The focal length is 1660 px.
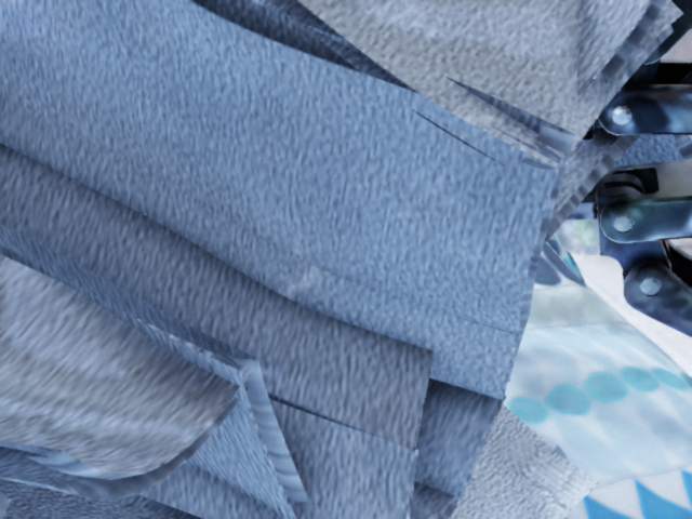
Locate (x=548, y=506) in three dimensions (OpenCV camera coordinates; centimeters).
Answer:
(6.8, 8.3, 55.4)

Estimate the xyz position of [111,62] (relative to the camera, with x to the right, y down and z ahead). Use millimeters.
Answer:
(-56, -47, 397)

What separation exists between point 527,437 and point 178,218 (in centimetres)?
19.8

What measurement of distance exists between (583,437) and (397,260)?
27.7cm

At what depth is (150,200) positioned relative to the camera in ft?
1.387

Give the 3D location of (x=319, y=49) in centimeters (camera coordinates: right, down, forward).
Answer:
(-0.6, -4.7, 37.1)

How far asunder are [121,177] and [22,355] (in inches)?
2.89

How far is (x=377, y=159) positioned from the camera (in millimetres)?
374

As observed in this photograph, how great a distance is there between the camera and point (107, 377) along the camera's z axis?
363 mm

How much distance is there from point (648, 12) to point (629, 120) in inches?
1.66

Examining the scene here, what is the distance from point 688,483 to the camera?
631 millimetres

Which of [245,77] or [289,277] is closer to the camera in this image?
[245,77]

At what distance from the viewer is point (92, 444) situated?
350 mm

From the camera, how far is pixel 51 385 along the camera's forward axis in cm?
36.2

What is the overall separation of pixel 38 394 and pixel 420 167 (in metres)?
0.097

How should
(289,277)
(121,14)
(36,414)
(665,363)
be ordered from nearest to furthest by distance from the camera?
(36,414)
(121,14)
(289,277)
(665,363)

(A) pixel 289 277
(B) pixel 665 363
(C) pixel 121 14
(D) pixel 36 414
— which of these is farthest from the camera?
(B) pixel 665 363

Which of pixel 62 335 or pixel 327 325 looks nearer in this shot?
pixel 62 335

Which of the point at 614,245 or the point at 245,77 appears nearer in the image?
the point at 245,77

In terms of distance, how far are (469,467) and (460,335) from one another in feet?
0.153

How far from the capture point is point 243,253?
1.361ft

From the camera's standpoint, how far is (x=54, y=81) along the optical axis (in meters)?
0.415

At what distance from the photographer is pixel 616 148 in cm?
43.2
